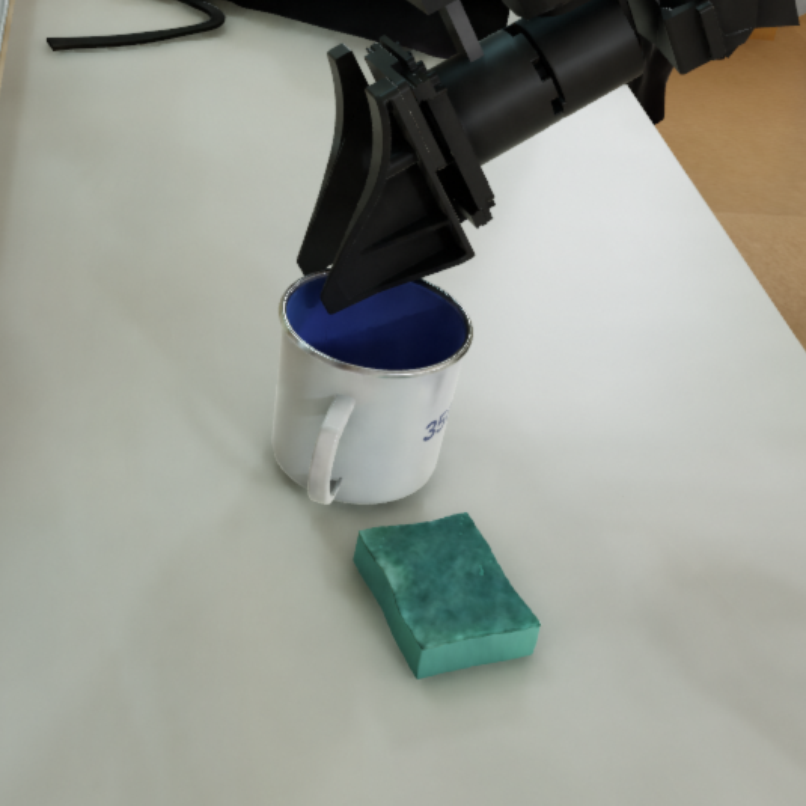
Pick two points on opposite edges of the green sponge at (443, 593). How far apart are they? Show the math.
Actual size ≈ 6.0 cm
Opposite edges: (387, 623), (498, 565)
Size in the image = √((498 - 387)² + (623 - 565)²) = 125 px
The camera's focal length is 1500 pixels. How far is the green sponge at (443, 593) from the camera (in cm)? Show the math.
Depth = focal length × actual size / size in the image = 1500 × 6.0 / 125 = 72.0 cm
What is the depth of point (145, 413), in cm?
79.7
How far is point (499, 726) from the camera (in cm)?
64.8
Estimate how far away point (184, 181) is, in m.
1.024
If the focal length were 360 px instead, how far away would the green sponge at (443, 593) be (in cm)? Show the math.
Depth = focal length × actual size / size in the image = 360 × 6.0 / 125 = 17.3 cm
